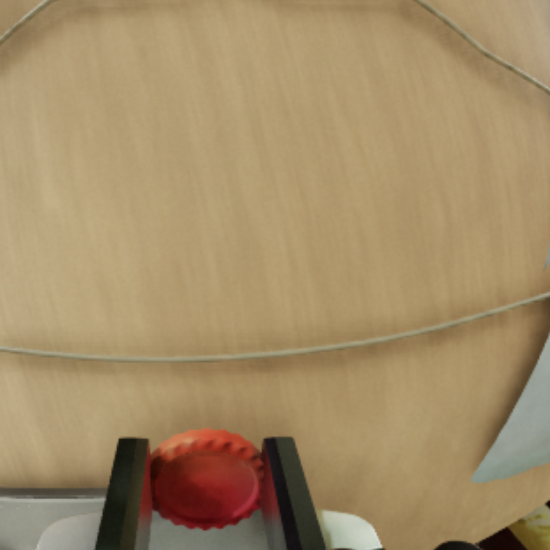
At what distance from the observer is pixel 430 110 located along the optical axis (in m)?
0.12

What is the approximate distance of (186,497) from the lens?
100mm

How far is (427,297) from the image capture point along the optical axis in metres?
0.14

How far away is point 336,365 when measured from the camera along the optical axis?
0.441 feet

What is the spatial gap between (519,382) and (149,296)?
0.15m

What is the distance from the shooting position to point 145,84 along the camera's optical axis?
0.11 metres

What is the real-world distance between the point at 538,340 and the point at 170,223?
0.15m

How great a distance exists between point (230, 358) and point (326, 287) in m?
0.04

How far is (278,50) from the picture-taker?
4.49 inches

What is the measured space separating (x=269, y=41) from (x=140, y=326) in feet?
0.32

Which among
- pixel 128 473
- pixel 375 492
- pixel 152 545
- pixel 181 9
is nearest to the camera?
pixel 128 473

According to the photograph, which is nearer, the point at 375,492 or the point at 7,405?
the point at 7,405

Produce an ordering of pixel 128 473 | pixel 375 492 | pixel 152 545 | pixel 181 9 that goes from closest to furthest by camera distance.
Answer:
1. pixel 128 473
2. pixel 181 9
3. pixel 152 545
4. pixel 375 492

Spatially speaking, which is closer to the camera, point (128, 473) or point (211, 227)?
point (128, 473)

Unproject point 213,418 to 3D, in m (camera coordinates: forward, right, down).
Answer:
(0.131, -0.018, 0.048)

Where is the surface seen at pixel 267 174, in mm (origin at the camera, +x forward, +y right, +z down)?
(120, -2, -30)

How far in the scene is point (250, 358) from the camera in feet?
0.41

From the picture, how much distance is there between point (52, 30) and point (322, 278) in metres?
0.12

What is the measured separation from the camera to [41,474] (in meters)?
0.13

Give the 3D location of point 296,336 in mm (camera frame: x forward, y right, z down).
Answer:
(130, 7, 19)

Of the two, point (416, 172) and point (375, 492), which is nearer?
point (416, 172)

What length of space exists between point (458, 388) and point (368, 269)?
6.2cm

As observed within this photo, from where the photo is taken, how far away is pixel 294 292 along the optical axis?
5.03 inches
